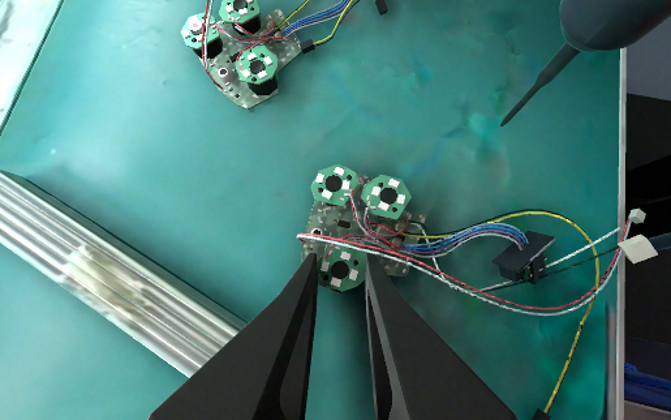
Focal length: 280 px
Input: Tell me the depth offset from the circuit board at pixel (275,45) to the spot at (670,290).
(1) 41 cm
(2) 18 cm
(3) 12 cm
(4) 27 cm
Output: (1)
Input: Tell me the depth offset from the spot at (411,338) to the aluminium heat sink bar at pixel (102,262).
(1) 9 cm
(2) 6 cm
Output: (2)
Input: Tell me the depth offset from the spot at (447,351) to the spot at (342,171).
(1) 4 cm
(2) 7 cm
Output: (2)
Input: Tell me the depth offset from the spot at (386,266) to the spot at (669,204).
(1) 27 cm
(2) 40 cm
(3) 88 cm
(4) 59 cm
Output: (2)
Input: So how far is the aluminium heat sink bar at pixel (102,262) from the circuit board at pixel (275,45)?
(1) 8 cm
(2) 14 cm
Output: (2)
